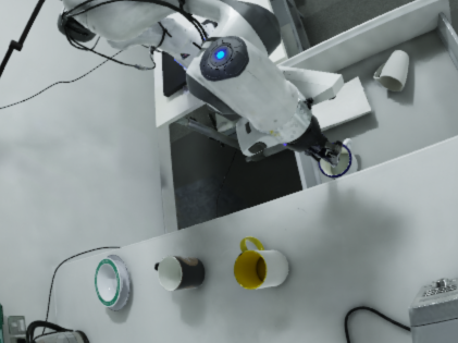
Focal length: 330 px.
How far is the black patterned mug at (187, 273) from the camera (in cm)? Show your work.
Physical size ≈ 12.5 cm
Edge pixels: (157, 273), (205, 273)
Size in pixels = 205 - 157 = 48 px
Distance from the camera = focal length * physical size / size in pixels = 330 * 12.5 / 48 = 85.9 cm
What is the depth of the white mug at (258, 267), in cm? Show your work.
Physical size ≈ 9.3 cm
Edge pixels: (248, 289), (267, 250)
Size in pixels = sqrt((267 - 248)^2 + (289 - 250)^2) = 43 px
Distance from the camera = focal length * physical size / size in pixels = 330 * 9.3 / 43 = 71.4 cm
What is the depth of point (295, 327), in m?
0.676
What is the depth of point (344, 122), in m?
0.902
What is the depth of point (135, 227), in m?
1.905
